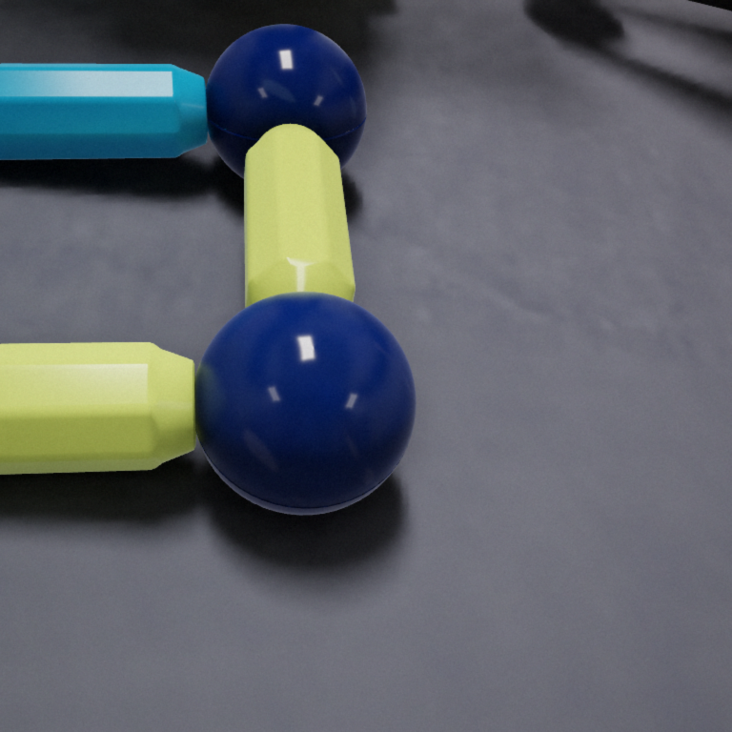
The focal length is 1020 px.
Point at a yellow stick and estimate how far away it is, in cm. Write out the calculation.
Pixel: (91, 389)
Edges: (96, 343), (98, 471)
Size in the image = √((98 - 96)² + (471 - 343)²) = 128 px
Real size ≈ 1.9 cm
Distance = focal length × real size / size in the image = 1020 × 1.9 / 128 = 15.1 cm
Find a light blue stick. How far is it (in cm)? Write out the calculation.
Pixel: (55, 112)
Edges: (103, 64), (103, 157)
Size in the image = 157 - 64 = 93 px
Real size ≈ 1.8 cm
Distance = focal length × real size / size in the image = 1020 × 1.8 / 93 = 19.7 cm
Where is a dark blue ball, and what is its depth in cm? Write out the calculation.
Pixel: (289, 406)
Edges: (305, 291), (305, 514)
Size in the image = 514 - 291 = 223 px
Real size ≈ 3.3 cm
Distance = focal length × real size / size in the image = 1020 × 3.3 / 223 = 15.1 cm
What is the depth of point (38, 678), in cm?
13.5
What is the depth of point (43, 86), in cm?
19.9
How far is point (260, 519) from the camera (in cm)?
16.1
